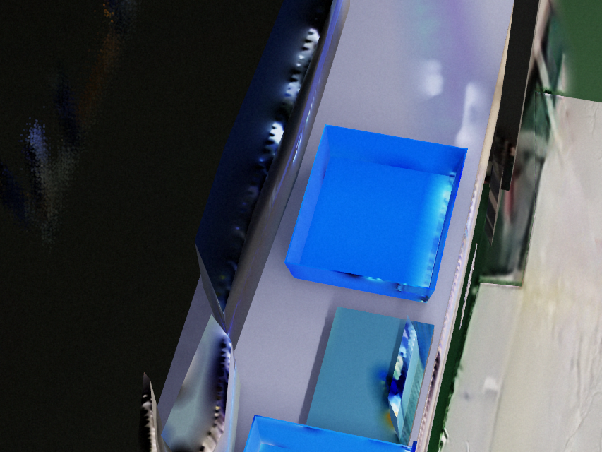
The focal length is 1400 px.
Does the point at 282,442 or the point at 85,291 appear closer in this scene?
the point at 282,442

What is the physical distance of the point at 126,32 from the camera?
319.2 centimetres

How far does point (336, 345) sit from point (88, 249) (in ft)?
2.69

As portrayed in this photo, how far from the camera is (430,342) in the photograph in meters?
2.22

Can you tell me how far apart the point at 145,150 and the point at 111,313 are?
40.2 centimetres

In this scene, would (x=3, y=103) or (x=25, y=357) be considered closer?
(x=25, y=357)

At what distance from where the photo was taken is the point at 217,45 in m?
3.16

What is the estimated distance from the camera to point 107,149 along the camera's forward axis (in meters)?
3.01

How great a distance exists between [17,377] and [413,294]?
0.87 meters

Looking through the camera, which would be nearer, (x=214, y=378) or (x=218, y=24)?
(x=214, y=378)

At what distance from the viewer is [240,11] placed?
3.21m

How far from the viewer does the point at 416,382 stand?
2187 mm

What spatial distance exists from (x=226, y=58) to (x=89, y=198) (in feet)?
1.53

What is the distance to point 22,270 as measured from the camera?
9.341ft

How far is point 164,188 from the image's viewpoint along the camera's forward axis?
9.668ft

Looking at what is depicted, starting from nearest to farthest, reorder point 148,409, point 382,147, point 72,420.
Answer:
point 148,409 → point 382,147 → point 72,420

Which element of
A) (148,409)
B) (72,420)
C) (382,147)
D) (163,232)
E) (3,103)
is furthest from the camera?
(3,103)

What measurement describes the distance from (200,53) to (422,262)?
1.01m

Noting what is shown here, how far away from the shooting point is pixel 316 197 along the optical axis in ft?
7.93

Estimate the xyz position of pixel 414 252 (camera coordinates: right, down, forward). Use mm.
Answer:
(191, 44, 2360)

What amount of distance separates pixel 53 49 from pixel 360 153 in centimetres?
101.4

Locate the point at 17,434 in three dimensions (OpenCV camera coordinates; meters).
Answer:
(-0.534, 0.394, 2.644)

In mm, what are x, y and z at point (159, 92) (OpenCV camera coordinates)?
(-311, -295, 3092)
